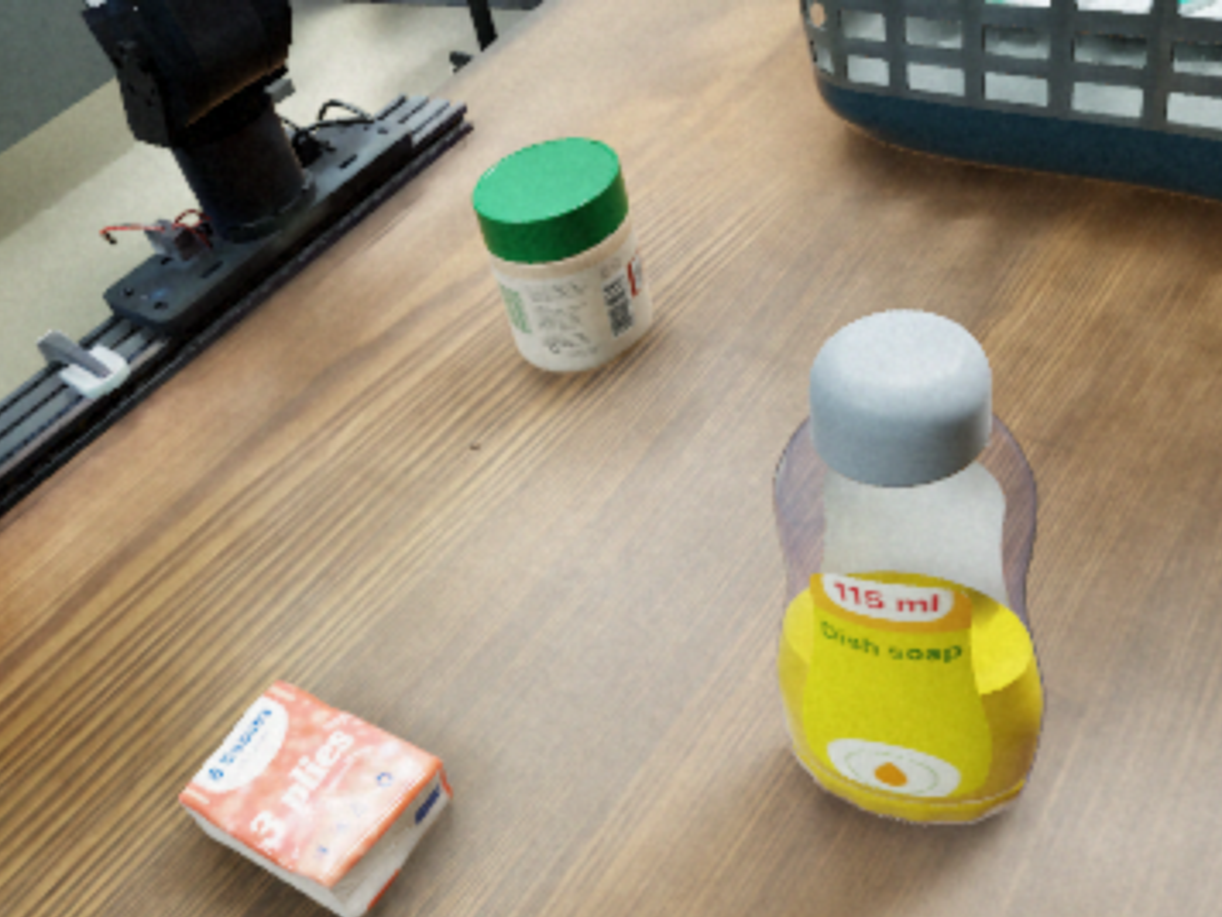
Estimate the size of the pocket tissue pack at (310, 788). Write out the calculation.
Physical size: about 7.4 cm
Opposite edges: (228, 738), (411, 851)
Size in the image = sqrt((411 - 228)^2 + (851 - 738)^2) = 215 px
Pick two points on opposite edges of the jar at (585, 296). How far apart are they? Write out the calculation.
Physical size: about 6.2 cm
Opposite edges: (508, 321), (644, 278)
Size in the image = sqrt((644 - 508)^2 + (321 - 278)^2) = 143 px
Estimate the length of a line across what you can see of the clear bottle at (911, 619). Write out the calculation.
Physical size: about 5.8 cm
Opposite edges: (779, 622), (1029, 617)
Size in the image = sqrt((1029 - 779)^2 + (622 - 617)^2) = 250 px
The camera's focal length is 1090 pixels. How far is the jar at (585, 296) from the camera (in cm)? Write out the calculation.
Distance from the camera = focal length * physical size / size in the image = 1090 * 6.2 / 143 = 47.3 cm
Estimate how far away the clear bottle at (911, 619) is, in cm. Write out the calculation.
Distance from the camera = focal length * physical size / size in the image = 1090 * 5.8 / 250 = 25.3 cm
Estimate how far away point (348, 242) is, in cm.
63.8
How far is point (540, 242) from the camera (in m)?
0.442
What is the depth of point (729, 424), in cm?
44.7
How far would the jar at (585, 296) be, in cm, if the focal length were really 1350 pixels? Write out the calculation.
Distance from the camera = focal length * physical size / size in the image = 1350 * 6.2 / 143 = 58.5 cm
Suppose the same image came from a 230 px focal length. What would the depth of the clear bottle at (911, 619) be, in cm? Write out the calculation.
Distance from the camera = focal length * physical size / size in the image = 230 * 5.8 / 250 = 5.3 cm
